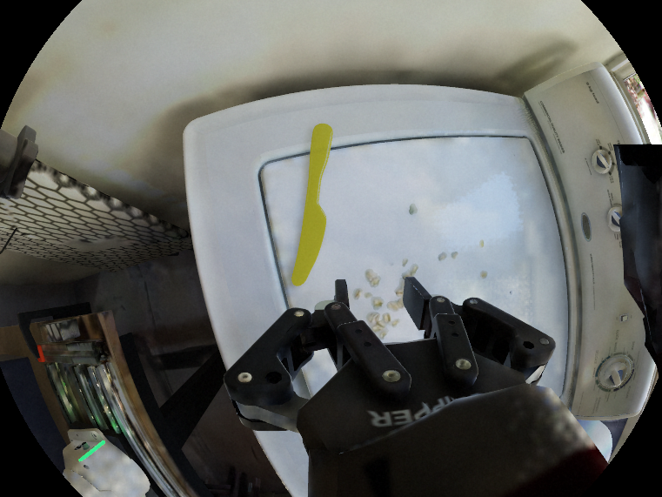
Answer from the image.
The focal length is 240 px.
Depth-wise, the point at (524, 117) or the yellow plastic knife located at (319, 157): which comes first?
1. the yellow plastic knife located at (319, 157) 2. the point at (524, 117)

1. the yellow plastic knife located at (319, 157)

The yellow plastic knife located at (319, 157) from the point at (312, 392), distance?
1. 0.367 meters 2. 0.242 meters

2. 0.242 meters

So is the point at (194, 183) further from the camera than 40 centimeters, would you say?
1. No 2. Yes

1. No

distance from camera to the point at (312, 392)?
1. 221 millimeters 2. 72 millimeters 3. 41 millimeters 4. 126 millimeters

1. 221 millimeters

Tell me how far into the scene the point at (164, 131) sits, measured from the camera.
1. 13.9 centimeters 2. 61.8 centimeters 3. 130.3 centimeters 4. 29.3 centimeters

4. 29.3 centimeters

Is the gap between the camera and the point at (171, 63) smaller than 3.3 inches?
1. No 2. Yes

1. No

